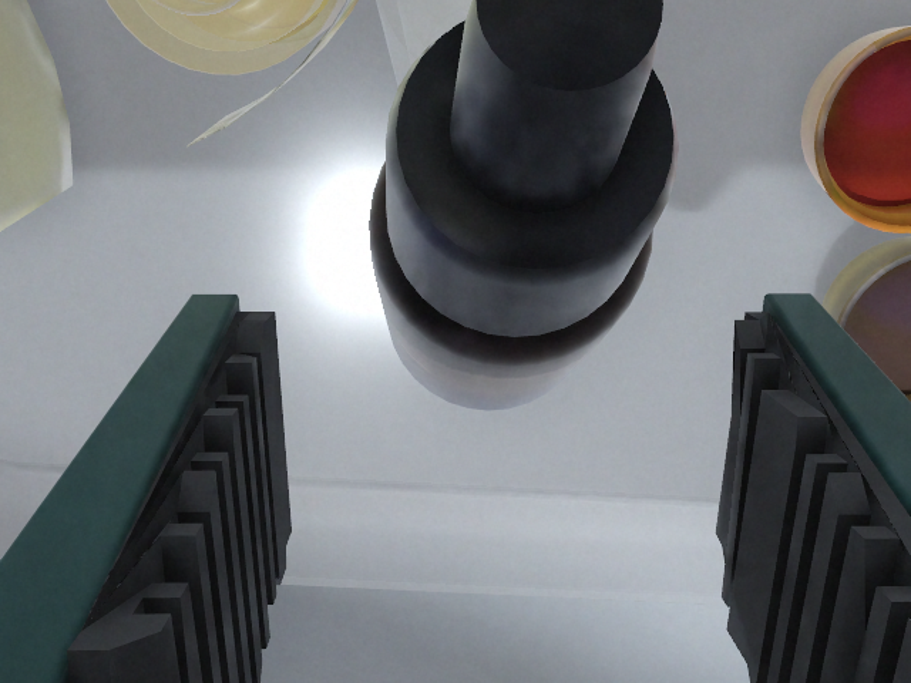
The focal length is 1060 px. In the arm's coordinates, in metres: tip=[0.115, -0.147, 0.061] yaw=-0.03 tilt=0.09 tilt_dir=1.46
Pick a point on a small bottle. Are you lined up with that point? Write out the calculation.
Small bottle: pixel (219, 49)
Where the gripper would land: (494, 372)
Error right in the image ~ -0.028 m
Error up in the image ~ 0.030 m
Image right, in the arm's axes = (cos(yaw), sin(yaw)) = (cos(-0.03), sin(-0.03)) = (1.000, -0.030)
Image up, in the arm's axes = (-sin(yaw), cos(yaw)) = (0.030, 1.000)
Move = error right * image right + error up * image up = -0.028 * (1.000, -0.030) + 0.030 * (0.030, 1.000) = (-0.027, 0.031) m
Goal = tip + move = (0.115, -0.147) + (-0.027, 0.031) = (0.088, -0.116) m
Distance to move = sqrt((-0.027)**2 + 0.031**2) = 0.041 m
Lined up (within 0.02 m)? 0.041 >= 0.02, so no
